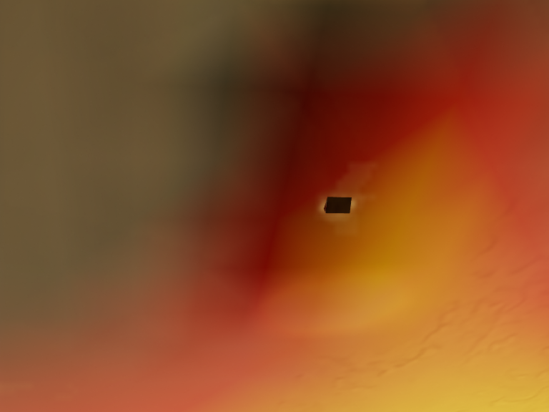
How far is the dark brown rectangular block at pixel x=332, y=203 from where the picture was taken?
=> 157 mm
How far is the point at x=235, y=159 from where the picture was taken?
=> 143 mm
How far is the point at x=137, y=290 from where the picture was taken?
=> 169 mm
How far is the point at x=530, y=182 from where the picture was taken?
=> 166 mm
How far is the point at x=160, y=388 from where the picture was taken?
=> 207 mm
